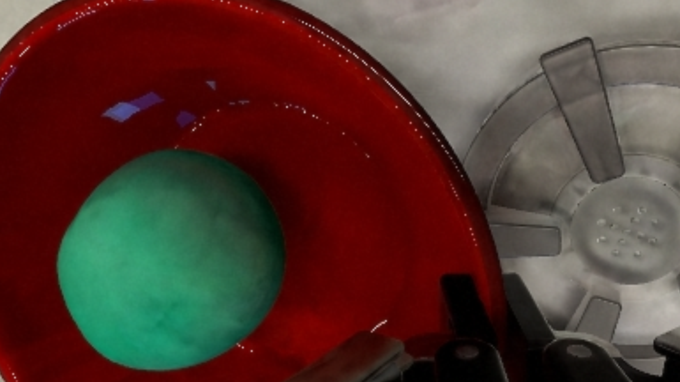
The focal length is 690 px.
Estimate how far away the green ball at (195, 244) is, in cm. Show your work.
Actual size ≈ 6.3 cm
Edge pixels: (73, 321), (270, 198)
Size in the image = √((270 - 73)² + (321 - 198)²) = 232 px
Distance from the camera = focal length × actual size / size in the image = 690 × 6.3 / 232 = 18.7 cm
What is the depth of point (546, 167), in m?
0.253
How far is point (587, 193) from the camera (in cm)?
24.7
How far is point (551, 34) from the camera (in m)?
0.246
